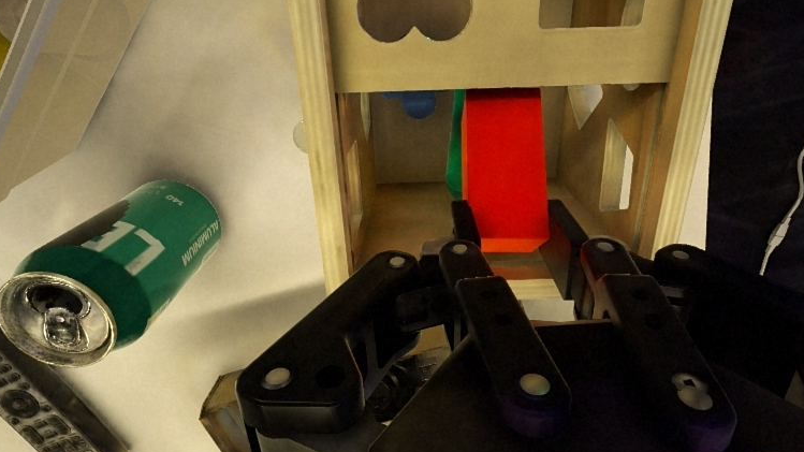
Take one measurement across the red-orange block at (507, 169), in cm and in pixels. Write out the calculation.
True size ≈ 3.1 cm
Edges: (462, 172), (545, 167)
Apparent size = √((545 − 462)² + (172 − 167)²) = 83 px
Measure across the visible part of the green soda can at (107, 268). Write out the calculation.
True size ≈ 6.7 cm
Edges: (80, 223), (145, 331)
Apparent size = √((145 − 80)² + (331 − 223)²) = 126 px
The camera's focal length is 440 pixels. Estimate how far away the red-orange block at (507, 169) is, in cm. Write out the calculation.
Distance from the camera = focal length × true size ÷ apparent size = 440 × 3.1 ÷ 83 = 16.4 cm
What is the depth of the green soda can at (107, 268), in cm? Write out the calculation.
Distance from the camera = focal length × true size ÷ apparent size = 440 × 6.7 ÷ 126 = 23.4 cm
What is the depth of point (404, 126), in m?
0.282
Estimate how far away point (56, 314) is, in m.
0.210
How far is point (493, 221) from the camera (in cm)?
15.8
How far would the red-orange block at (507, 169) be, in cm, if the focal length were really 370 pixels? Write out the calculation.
Distance from the camera = focal length × true size ÷ apparent size = 370 × 3.1 ÷ 83 = 13.8 cm
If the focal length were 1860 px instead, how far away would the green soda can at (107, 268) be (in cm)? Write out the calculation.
Distance from the camera = focal length × true size ÷ apparent size = 1860 × 6.7 ÷ 126 = 98.9 cm
